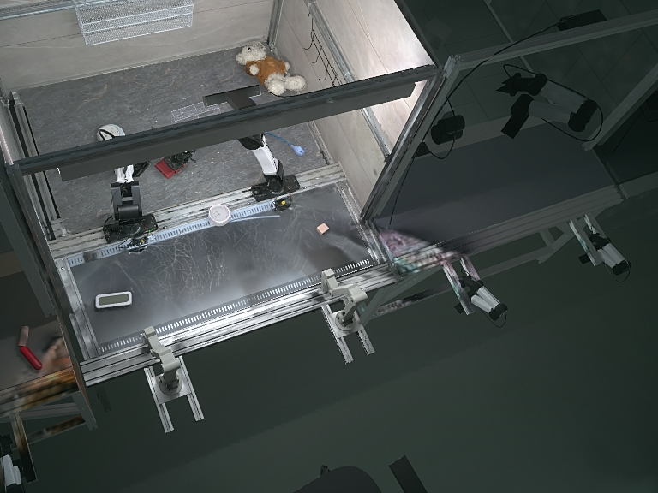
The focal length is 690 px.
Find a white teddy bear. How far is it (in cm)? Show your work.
Location: (274, 74)
Edge pixels: (243, 49), (295, 90)
Size in pixels = √((295 - 243)² + (90 - 49)²) = 66 px
True size ≈ 29.3 cm
Distance from the camera = focal length · true size / size in pixels = 690 · 29.3 / 66 = 306.3 cm
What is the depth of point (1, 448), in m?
2.165
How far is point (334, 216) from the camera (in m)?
2.892
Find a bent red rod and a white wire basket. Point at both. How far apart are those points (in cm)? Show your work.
Bent red rod: at (24, 339), depth ≈ 239.5 cm
White wire basket: at (81, 26), depth ≈ 257.8 cm
Gap across the image ≈ 115.6 cm
Depth gap = 257.8 - 239.5 = 18.3 cm
Distance = √(gap across the image² + depth gap²) = √(115.6² + 18.3²) = 117.0 cm
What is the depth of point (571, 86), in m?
3.345
